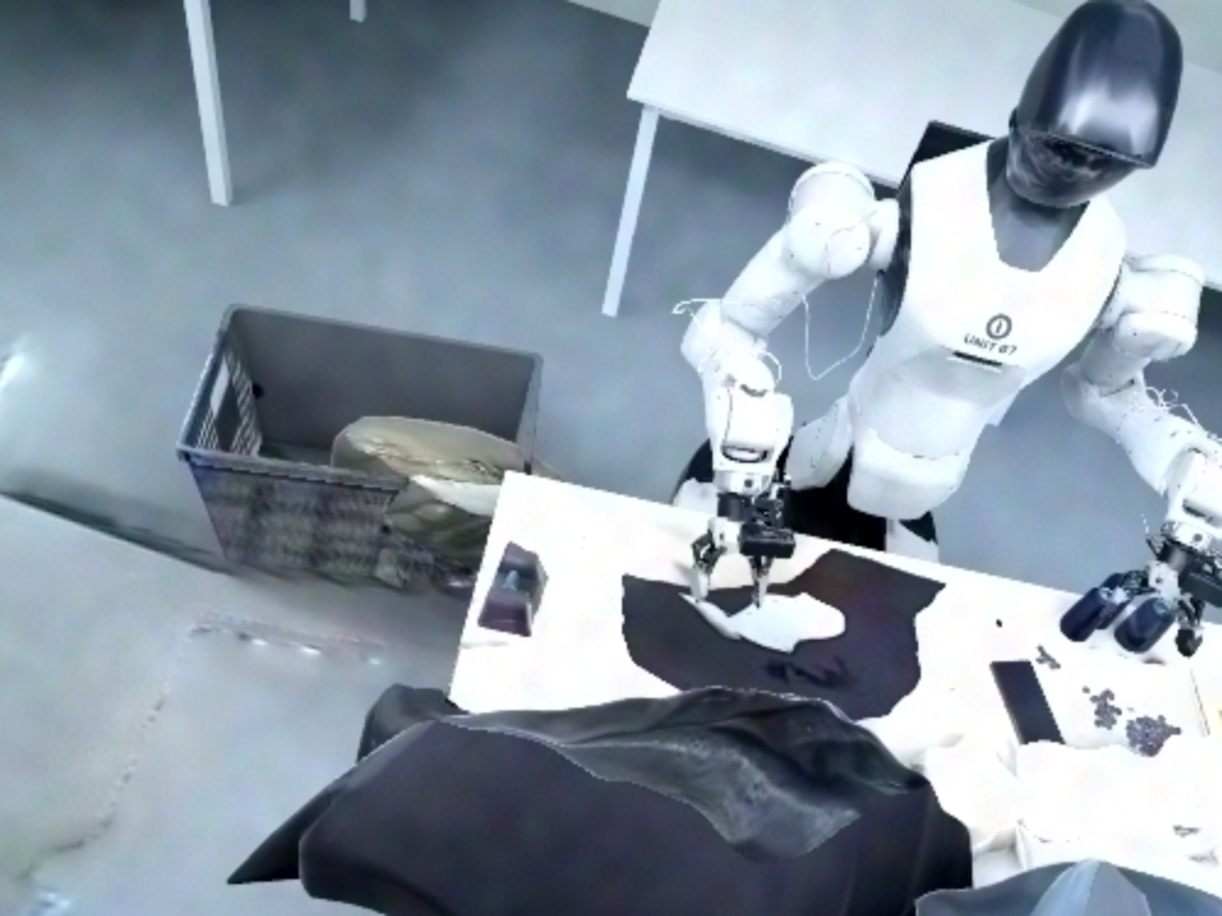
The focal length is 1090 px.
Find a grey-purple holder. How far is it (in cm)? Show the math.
Location: (530, 579)
Opposite edges: (502, 631), (528, 551)
Size in the image = sqrt((528 - 502)^2 + (631 - 551)^2) = 84 px
Actual size: about 12.3 cm
Distance from the camera = focal length * actual size / size in the image = 1090 * 12.3 / 84 = 159.6 cm
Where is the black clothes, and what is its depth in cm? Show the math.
Location: (718, 851)
Opposite edges: (330, 799), (947, 863)
Size in the image = sqrt((947 - 330)^2 + (863 - 799)^2) = 620 px
Actual size: about 75.3 cm
Distance from the camera = focal length * actual size / size in the image = 1090 * 75.3 / 620 = 132.4 cm
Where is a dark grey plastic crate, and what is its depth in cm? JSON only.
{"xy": [285, 471], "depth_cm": 206.8}
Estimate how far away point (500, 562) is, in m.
1.608
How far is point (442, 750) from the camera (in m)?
1.241
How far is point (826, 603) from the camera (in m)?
1.787
